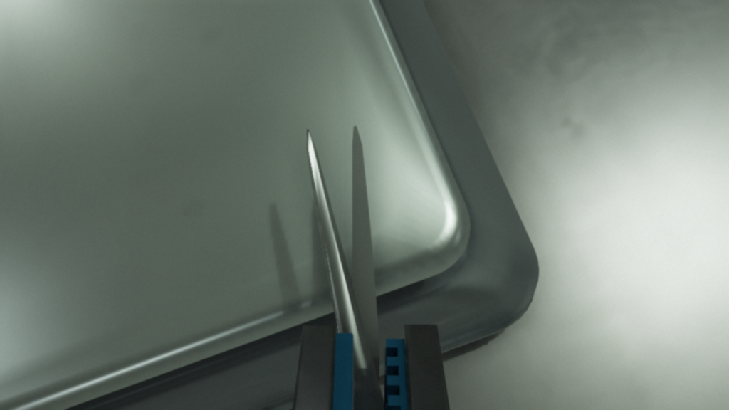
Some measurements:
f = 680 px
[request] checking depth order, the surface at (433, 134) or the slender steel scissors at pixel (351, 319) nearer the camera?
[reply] It looks like the slender steel scissors at pixel (351, 319) is nearer.
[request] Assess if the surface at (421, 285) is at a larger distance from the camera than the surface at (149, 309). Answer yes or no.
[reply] yes
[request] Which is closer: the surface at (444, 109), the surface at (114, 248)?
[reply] Closer: the surface at (114, 248)
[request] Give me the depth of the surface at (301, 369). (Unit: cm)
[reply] Around 11.2 centimetres.
